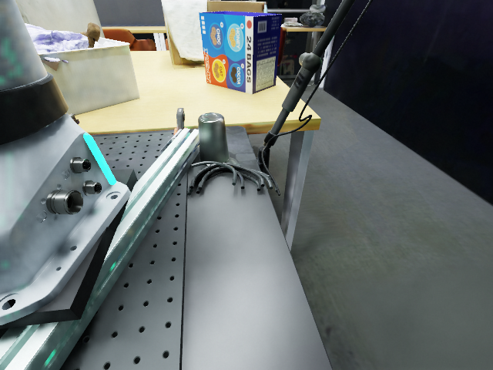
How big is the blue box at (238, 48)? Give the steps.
Actual span: about 29.9 cm
Opposite edges: (236, 90), (240, 11)
Apparent span = sqrt((240 - 236)^2 + (90 - 11)^2) = 79 px
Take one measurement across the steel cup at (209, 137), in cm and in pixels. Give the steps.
Actual span: about 5.3 cm
Opposite edges: (198, 138), (226, 137)
Apparent span = sqrt((226 - 198)^2 + (138 - 137)^2) = 28 px
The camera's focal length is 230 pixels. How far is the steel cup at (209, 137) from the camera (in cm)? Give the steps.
Depth = focal length * actual span / apparent span = 230 * 5.3 / 28 = 43.5 cm
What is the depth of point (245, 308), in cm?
26.0
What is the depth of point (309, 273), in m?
1.101
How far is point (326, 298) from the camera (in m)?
1.008
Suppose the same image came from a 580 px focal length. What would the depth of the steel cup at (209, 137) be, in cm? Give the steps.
Depth = focal length * actual span / apparent span = 580 * 5.3 / 28 = 109.8 cm
